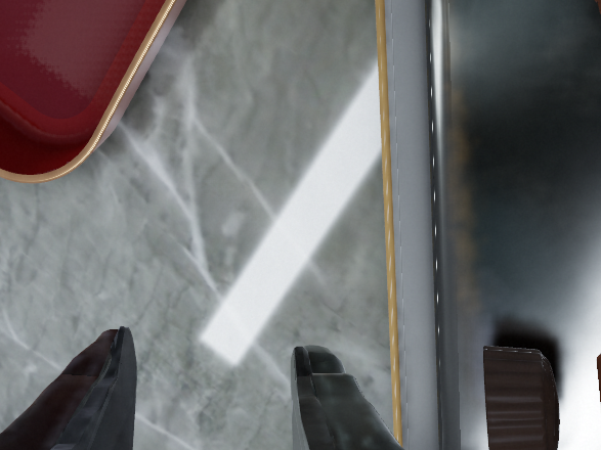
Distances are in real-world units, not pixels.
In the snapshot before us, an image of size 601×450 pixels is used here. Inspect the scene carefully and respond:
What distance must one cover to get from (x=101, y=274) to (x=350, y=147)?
0.298 feet

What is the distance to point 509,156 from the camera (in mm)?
261

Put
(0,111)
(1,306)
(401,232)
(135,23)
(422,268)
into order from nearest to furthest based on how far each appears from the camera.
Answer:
(401,232) < (422,268) < (135,23) < (0,111) < (1,306)

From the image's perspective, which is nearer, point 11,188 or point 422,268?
point 422,268

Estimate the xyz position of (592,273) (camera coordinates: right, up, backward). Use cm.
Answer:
(7.3, -1.2, -26.2)

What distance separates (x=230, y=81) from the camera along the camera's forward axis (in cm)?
28.5

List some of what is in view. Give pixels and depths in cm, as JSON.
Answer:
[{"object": "dark chocolate", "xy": [524, 418], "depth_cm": 25.5}]

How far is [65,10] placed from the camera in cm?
29.3

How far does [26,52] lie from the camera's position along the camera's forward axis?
0.301m

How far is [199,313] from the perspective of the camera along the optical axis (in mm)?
306

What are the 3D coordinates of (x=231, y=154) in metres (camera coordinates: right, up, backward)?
(-0.019, 0.020, -0.290)

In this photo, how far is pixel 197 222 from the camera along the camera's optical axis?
29.9 cm

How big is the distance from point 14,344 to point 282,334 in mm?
95

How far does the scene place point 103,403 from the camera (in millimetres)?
115

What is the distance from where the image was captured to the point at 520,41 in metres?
0.254

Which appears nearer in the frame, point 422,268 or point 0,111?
point 422,268

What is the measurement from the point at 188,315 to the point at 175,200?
0.035 m

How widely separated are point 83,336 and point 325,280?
0.278ft
